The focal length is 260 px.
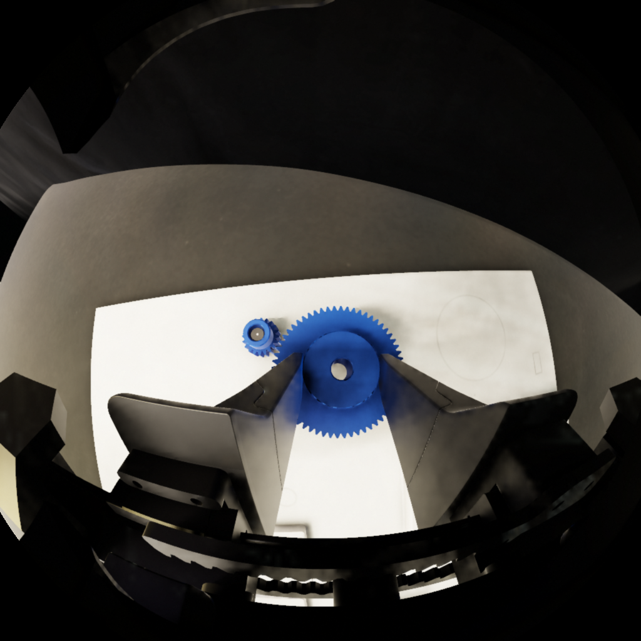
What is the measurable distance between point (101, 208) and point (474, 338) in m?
0.383

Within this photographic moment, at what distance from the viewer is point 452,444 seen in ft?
0.171

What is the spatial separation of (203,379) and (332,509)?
4.57 inches

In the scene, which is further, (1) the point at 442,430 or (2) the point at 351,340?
(2) the point at 351,340

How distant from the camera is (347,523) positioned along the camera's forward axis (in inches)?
4.98

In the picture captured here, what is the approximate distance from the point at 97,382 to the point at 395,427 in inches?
8.34

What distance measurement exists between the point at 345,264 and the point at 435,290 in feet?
0.217

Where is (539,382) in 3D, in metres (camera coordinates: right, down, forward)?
(0.175, 0.049, 0.149)

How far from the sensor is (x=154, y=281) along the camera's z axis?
17.3cm

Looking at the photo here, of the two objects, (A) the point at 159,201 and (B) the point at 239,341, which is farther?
(A) the point at 159,201

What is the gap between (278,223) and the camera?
0.186m

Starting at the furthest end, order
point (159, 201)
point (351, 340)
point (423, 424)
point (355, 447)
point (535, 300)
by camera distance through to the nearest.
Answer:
point (159, 201), point (535, 300), point (355, 447), point (351, 340), point (423, 424)

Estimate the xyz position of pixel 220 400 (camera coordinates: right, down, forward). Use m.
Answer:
(-0.062, 0.050, 0.146)

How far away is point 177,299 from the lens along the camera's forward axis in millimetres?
163

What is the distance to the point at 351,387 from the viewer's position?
0.104 meters

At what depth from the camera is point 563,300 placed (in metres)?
0.175

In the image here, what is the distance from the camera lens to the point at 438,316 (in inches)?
6.37
